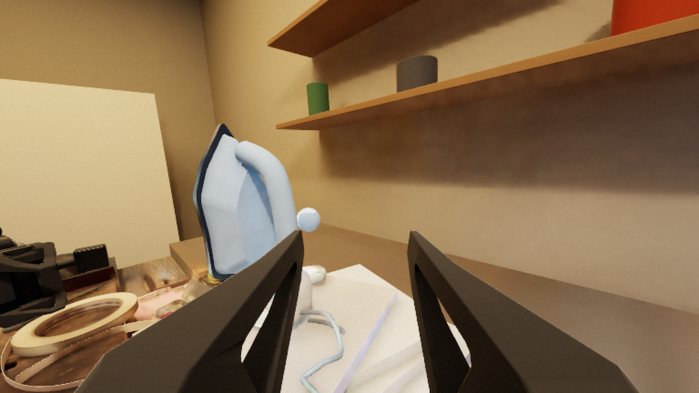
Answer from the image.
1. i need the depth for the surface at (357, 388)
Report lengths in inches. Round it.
about 11 in
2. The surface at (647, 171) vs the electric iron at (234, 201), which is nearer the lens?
the electric iron at (234, 201)
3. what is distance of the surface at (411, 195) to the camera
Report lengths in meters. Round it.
about 1.06 m
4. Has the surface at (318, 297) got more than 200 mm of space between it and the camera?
yes
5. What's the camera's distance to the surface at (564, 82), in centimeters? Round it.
about 64 cm
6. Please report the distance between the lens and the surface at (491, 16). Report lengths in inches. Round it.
about 30 in
